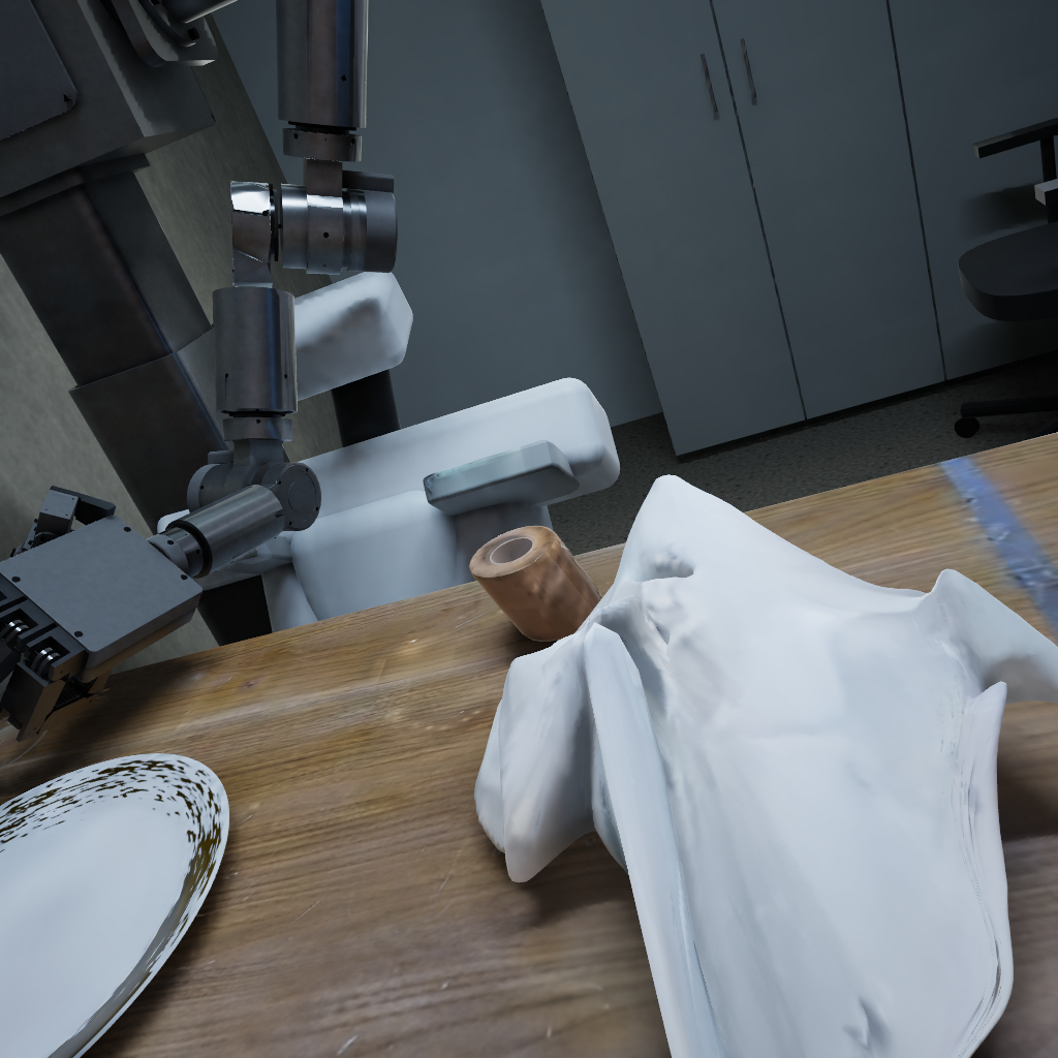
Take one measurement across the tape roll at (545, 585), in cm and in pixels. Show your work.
True size ~ 5.6 cm
Edges: (503, 611), (572, 551)
Apparent size = sqrt((572 - 503)**2 + (611 - 551)**2) = 91 px
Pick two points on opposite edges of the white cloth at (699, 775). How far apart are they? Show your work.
True size ~ 19.0 cm
Edges: (498, 707), (1006, 879)
Apparent size = sqrt((1006 - 498)**2 + (879 - 707)**2) = 536 px
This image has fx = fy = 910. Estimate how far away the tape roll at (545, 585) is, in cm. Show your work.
Depth = focal length * true size / apparent size = 910 * 5.6 / 91 = 56.0 cm
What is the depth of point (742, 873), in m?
0.299
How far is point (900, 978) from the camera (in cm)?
26.2
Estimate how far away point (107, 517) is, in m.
0.688
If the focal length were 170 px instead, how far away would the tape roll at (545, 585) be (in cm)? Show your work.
Depth = focal length * true size / apparent size = 170 * 5.6 / 91 = 10.5 cm
